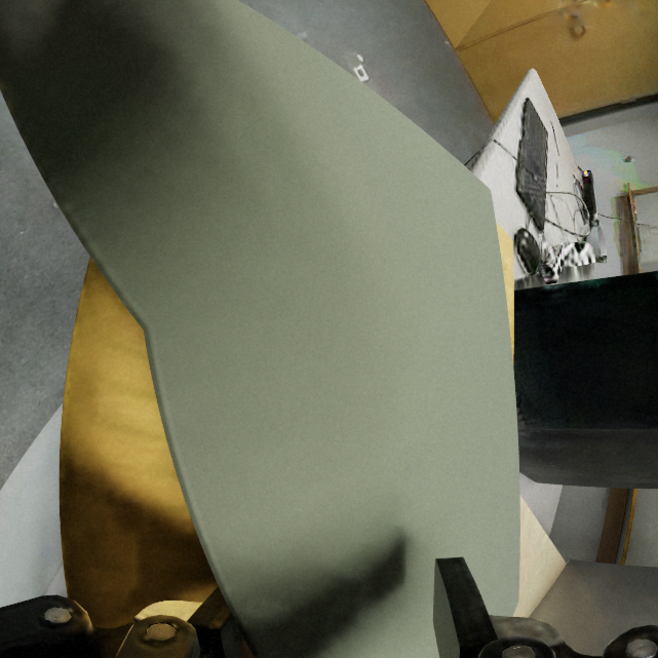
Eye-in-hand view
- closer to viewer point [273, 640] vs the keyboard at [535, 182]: point [273, 640]
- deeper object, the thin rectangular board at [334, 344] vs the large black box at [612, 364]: large black box
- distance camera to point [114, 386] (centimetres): 8.8
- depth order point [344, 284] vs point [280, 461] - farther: point [344, 284]
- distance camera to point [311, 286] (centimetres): 8.4
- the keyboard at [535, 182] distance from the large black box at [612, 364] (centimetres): 61.2
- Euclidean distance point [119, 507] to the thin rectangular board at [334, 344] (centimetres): 6.9
